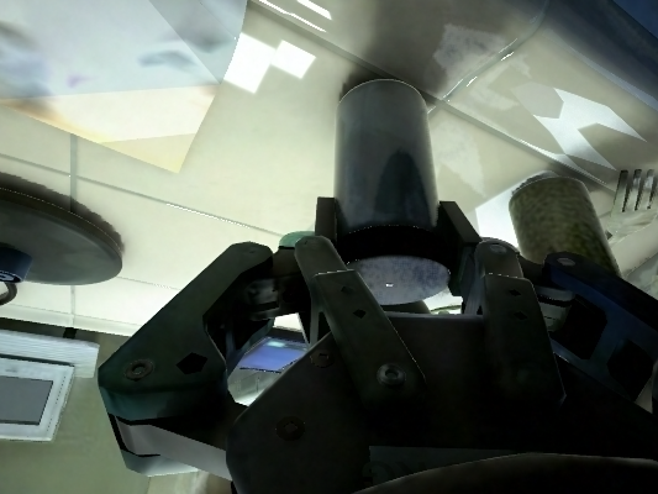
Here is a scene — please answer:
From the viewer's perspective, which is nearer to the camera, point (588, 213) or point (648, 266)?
point (588, 213)

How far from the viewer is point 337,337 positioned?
86mm

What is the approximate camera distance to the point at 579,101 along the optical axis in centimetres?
18.1

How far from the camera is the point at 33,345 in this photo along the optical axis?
1470 mm

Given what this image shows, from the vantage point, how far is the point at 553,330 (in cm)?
12.4

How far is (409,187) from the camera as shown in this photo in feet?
0.474

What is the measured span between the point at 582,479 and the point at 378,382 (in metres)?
0.038

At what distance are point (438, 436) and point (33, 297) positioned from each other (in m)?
0.492

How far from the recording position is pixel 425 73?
17.5cm

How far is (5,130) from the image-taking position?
20.9 cm

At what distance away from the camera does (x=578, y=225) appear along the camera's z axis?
0.701 ft

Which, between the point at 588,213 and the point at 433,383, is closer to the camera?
the point at 433,383

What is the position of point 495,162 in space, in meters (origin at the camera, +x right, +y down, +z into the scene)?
(0.092, -0.047, 0.224)

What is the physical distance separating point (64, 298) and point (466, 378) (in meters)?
0.468

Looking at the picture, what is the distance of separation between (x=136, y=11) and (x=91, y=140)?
86mm

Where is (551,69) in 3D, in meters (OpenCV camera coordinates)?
(0.090, -0.072, 0.165)

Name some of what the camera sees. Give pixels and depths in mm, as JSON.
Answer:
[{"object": "fork", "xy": [628, 215], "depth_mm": 243}]

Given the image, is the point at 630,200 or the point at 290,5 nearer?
the point at 290,5
